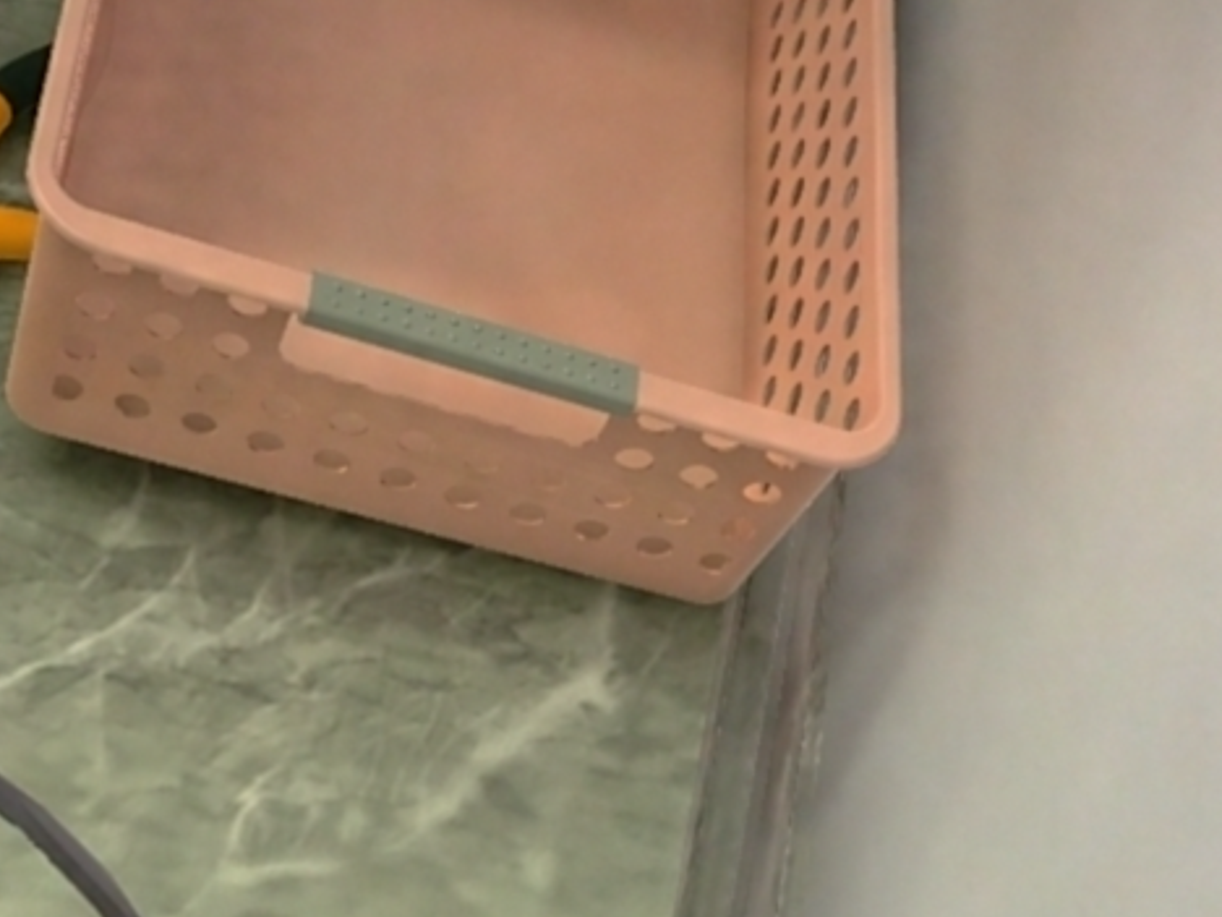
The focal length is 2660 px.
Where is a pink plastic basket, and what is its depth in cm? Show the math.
Position in the image: (505, 286)
Edge pixels: (26, 284), (897, 284)
Size in pixels = 897 - 26 = 871 px
Actual size ≈ 21.1 cm
Depth = focal length · actual size / size in pixels = 2660 · 21.1 / 871 = 64.4 cm
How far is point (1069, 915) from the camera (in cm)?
49.1
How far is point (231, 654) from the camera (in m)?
0.650
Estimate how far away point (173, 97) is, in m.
0.725
